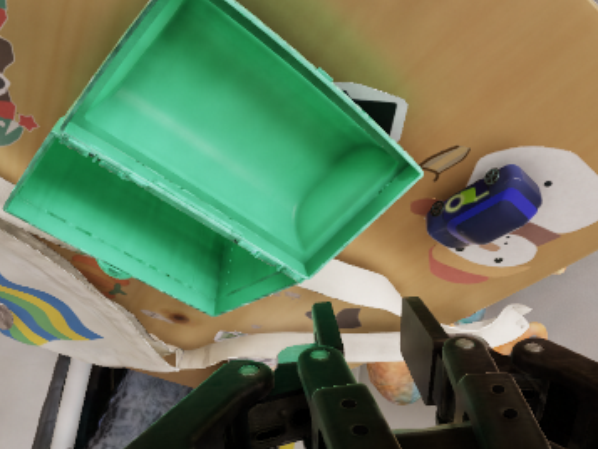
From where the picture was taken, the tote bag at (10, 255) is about 14.0 in away.
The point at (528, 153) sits 9.3 in from the camera.
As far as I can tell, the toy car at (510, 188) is 9.2 in from the camera.
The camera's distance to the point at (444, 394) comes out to 4.9 in.
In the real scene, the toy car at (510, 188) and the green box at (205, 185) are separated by 5.8 in, point to point.
